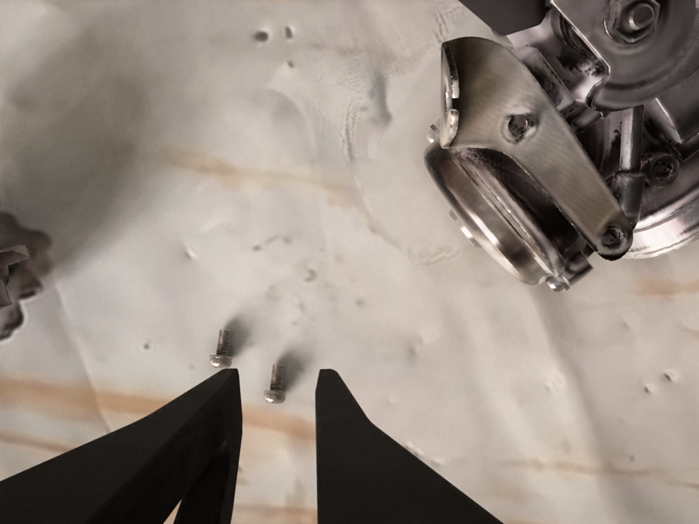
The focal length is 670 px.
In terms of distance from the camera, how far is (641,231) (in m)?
0.22

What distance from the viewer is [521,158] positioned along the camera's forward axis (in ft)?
0.58

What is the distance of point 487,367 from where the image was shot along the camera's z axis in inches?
10.32

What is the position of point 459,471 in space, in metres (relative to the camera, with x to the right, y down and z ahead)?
(0.043, 0.082, 0.263)

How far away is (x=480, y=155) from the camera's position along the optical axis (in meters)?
0.20

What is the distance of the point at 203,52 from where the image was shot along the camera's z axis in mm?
261

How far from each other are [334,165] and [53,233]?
4.48 inches

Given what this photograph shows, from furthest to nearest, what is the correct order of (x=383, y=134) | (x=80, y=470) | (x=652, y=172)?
1. (x=383, y=134)
2. (x=652, y=172)
3. (x=80, y=470)

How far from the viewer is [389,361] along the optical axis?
0.863 feet

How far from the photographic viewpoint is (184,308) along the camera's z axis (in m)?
0.26

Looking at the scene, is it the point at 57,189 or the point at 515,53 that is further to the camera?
the point at 57,189

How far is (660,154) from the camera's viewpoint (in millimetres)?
203

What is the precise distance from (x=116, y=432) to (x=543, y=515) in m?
0.22

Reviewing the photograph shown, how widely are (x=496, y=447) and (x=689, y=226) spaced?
0.11 meters

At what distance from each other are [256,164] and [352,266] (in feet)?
0.18

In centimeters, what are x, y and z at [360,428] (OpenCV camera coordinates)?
(0.1, 2.2, 8.9)

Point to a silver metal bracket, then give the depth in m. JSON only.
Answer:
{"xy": [481, 70], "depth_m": 0.168}

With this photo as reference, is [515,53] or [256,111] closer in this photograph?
[515,53]
